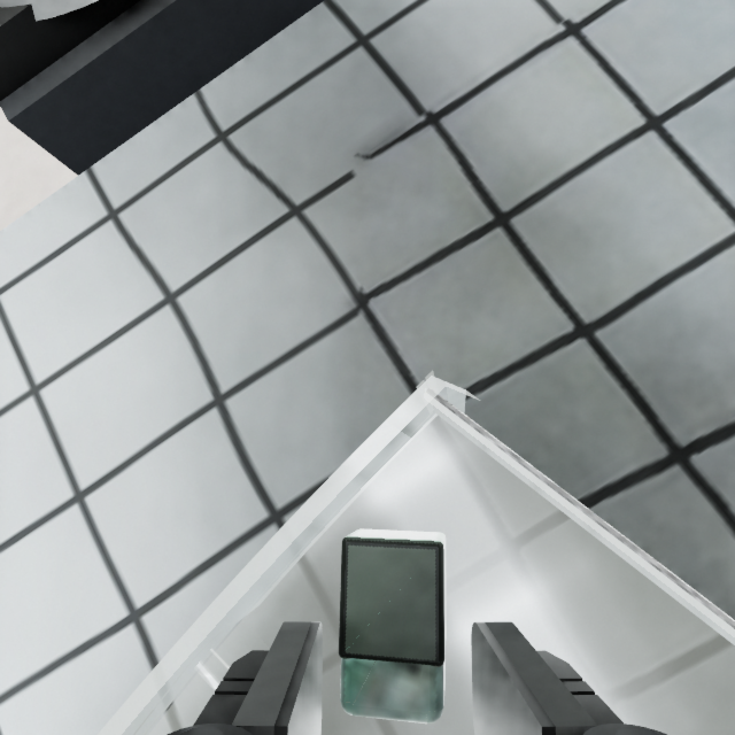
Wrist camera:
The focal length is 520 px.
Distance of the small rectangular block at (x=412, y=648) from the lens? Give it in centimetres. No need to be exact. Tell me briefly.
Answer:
The small rectangular block at (x=412, y=648) appears at a camera distance of 9 cm.
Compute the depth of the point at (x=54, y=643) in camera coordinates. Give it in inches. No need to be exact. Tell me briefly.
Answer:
The camera sees the point at (x=54, y=643) at a depth of 6 in.
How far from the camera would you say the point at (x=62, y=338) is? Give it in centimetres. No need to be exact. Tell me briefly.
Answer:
The range from the camera to the point at (x=62, y=338) is 16 cm.
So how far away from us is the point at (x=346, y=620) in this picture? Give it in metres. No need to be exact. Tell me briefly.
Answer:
The depth of the point at (x=346, y=620) is 0.10 m.
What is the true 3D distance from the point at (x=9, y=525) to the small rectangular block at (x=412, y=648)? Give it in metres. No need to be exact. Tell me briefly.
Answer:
Straight-line distance, the point at (x=9, y=525) to the small rectangular block at (x=412, y=648): 0.13 m.
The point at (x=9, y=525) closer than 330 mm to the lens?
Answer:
yes
